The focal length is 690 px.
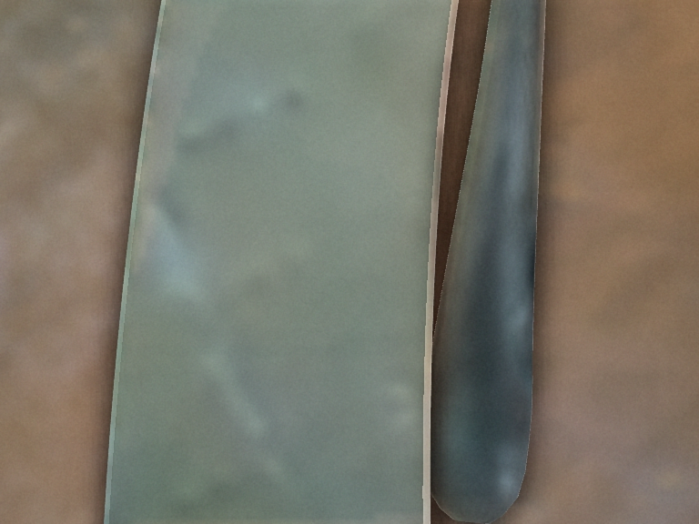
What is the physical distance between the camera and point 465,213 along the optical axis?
11.2cm

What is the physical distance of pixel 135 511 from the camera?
0.342 feet

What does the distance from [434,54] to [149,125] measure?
4.8 cm

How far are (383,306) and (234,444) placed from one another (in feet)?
0.10

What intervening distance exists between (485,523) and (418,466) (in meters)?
0.02

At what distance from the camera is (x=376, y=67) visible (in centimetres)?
11.3

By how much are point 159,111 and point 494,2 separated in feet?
0.18

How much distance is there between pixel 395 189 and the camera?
11.0 centimetres

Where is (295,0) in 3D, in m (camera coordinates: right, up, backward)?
(-0.009, 0.043, -0.114)

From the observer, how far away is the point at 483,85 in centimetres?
11.0

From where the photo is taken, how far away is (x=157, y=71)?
113 millimetres

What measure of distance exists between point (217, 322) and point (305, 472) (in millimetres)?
27

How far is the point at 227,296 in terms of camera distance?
0.11 m

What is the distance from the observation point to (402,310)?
108 millimetres

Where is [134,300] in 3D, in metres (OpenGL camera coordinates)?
(-0.034, -0.006, -0.108)

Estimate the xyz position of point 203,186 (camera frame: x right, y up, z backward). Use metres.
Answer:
(-0.023, 0.012, -0.110)

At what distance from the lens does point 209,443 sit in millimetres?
106

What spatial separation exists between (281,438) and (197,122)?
52mm
